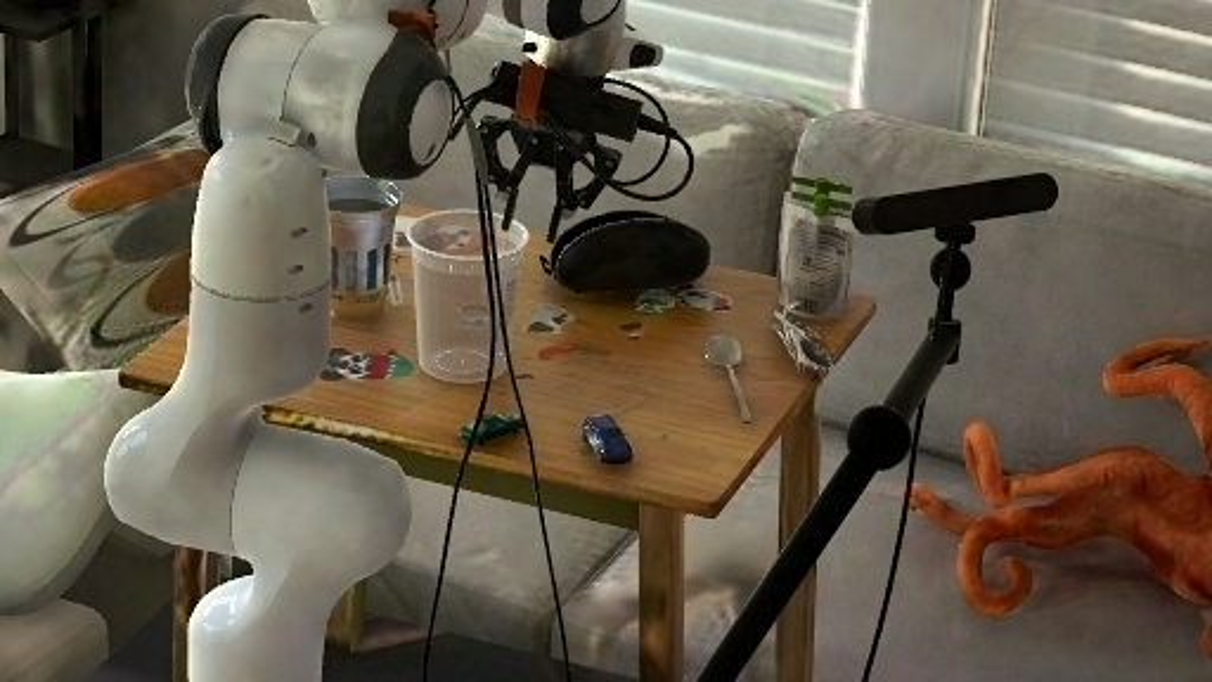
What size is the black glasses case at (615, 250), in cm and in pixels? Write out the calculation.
Physical size ≈ 16.4 cm
Edges: (549, 253), (709, 248)
Size in the image = sqrt((709 - 549)^2 + (253 - 248)^2) = 160 px
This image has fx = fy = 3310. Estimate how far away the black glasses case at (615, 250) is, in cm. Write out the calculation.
Distance from the camera = focal length * physical size / size in the image = 3310 * 16.4 / 160 = 339.3 cm
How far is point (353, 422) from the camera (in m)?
3.083
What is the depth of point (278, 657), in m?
2.681
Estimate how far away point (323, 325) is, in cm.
259.0
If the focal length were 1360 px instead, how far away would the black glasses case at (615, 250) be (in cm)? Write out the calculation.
Distance from the camera = focal length * physical size / size in the image = 1360 * 16.4 / 160 = 139.4 cm
